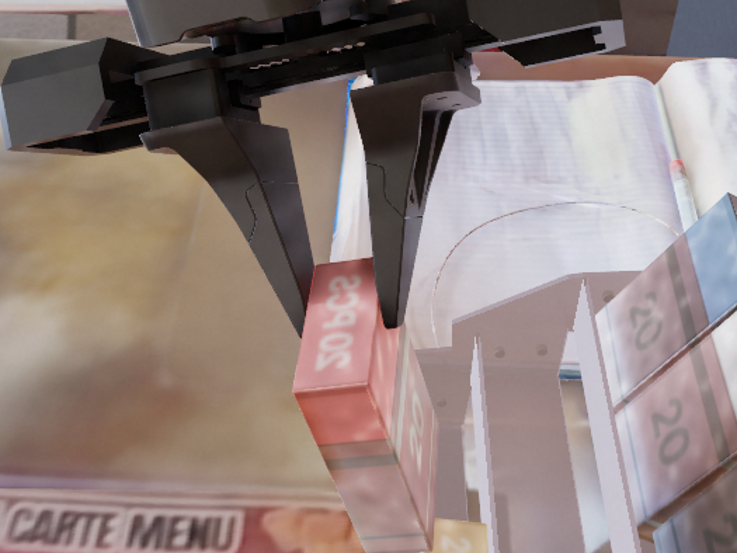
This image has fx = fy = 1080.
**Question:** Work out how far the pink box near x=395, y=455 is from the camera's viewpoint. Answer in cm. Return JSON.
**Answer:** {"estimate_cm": 32.3}

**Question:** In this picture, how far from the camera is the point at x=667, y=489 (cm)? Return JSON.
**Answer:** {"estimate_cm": 38.7}

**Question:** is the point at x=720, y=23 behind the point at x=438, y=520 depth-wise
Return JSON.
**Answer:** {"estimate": true}

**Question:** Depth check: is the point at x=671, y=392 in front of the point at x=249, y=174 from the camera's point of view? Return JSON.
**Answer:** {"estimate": false}

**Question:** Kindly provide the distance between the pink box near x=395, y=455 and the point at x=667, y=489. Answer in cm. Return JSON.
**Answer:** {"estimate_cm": 12.0}

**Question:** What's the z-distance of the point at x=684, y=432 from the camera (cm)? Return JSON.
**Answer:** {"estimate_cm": 39.1}

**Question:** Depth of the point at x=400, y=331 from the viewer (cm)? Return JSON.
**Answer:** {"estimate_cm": 35.1}

